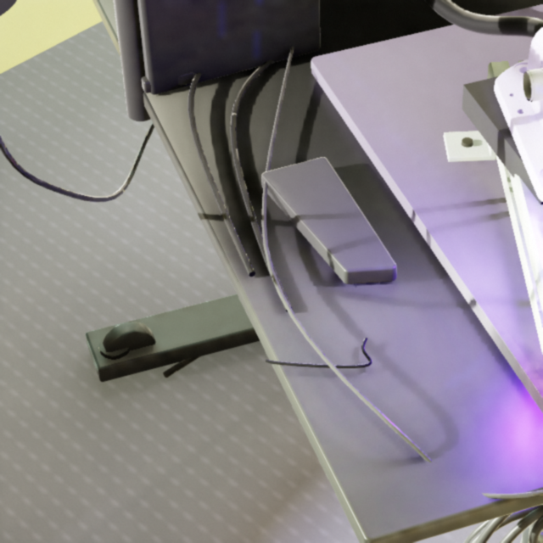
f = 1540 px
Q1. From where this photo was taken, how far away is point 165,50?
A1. 129.7 centimeters

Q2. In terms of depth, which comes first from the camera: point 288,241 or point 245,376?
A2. Point 288,241

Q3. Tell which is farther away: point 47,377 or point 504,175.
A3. Point 47,377

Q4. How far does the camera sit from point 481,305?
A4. 109.5 centimeters

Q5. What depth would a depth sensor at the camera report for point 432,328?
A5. 109.8 centimeters

